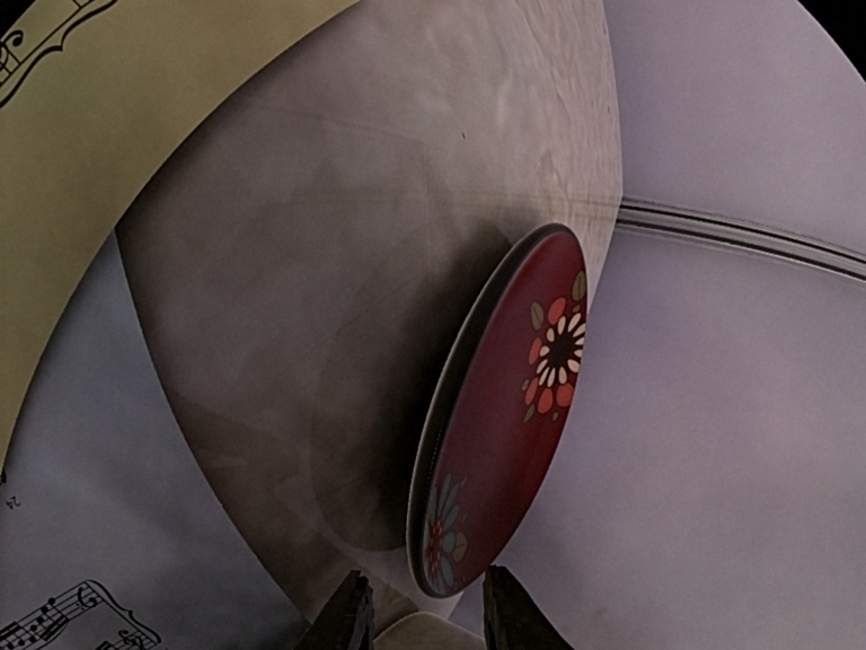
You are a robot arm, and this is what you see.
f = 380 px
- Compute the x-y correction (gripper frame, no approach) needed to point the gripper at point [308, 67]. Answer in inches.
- 0.8 inches to the left, then 4.6 inches up.
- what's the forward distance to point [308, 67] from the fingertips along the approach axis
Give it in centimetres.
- 0.5 centimetres.
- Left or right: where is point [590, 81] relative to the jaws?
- Right.
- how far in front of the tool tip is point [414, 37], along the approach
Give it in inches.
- 1.1 inches.
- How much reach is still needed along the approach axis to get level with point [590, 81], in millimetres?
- 182 millimetres.
